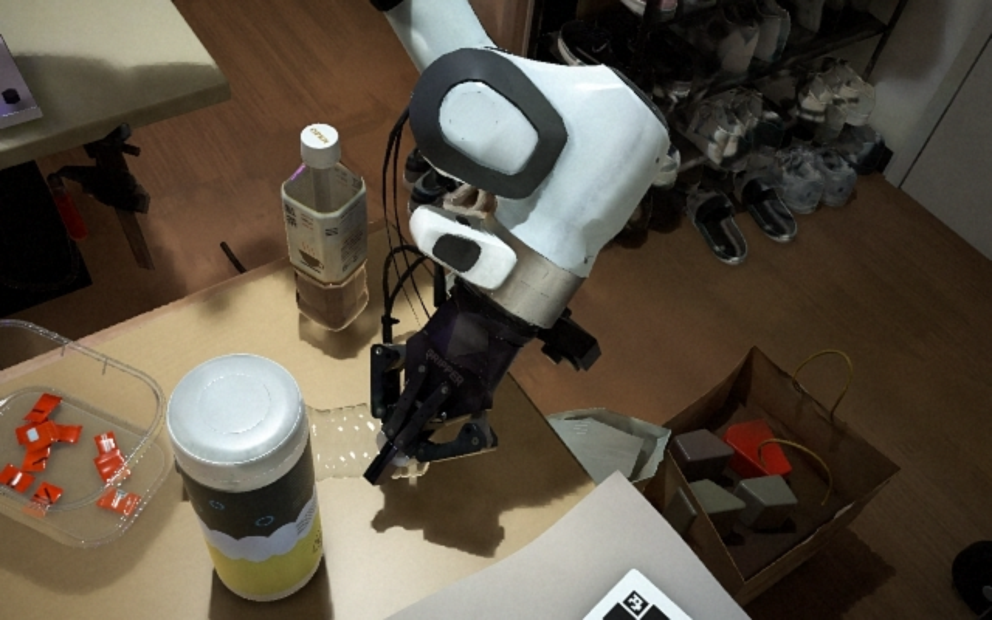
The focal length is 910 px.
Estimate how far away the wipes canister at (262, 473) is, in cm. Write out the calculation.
Physical span ≈ 8.0 cm
Edges: (187, 493), (312, 461)
Apparent span = √((312 - 187)² + (493 - 461)²) = 129 px
Depth = focal length · physical span / apparent span = 910 · 8.0 / 129 = 56.4 cm
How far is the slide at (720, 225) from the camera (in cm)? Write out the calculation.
Physical span ≈ 20.0 cm
Edges: (696, 190), (744, 260)
Apparent span = √((744 - 696)² + (260 - 190)²) = 85 px
Depth = focal length · physical span / apparent span = 910 · 20.0 / 85 = 214.1 cm
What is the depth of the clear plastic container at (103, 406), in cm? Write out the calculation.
Physical span ≈ 15.6 cm
Edges: (87, 347), (87, 548)
Apparent span = 548 - 347 = 201 px
Depth = focal length · physical span / apparent span = 910 · 15.6 / 201 = 70.6 cm
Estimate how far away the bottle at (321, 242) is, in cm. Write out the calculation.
Physical span ≈ 6.8 cm
Edges: (288, 243), (367, 242)
Apparent span = √((367 - 288)² + (243 - 242)²) = 79 px
Depth = focal length · physical span / apparent span = 910 · 6.8 / 79 = 78.3 cm
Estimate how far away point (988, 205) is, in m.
2.038
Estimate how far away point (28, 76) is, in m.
0.947
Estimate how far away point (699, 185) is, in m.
2.137
